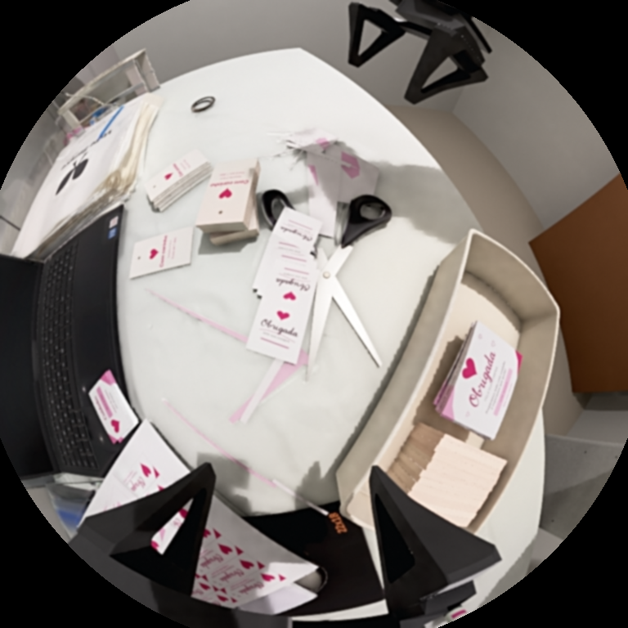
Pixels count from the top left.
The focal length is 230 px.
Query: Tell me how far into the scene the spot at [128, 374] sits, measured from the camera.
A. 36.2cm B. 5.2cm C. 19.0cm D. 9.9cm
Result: C.
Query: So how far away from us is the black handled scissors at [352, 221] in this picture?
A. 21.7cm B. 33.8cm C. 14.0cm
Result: A.
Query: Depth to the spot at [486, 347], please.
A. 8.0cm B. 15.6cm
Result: B.
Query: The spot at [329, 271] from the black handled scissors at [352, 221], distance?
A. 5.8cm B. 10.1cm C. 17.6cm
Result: A.
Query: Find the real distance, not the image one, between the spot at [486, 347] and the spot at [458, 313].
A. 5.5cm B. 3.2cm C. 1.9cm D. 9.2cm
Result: A.
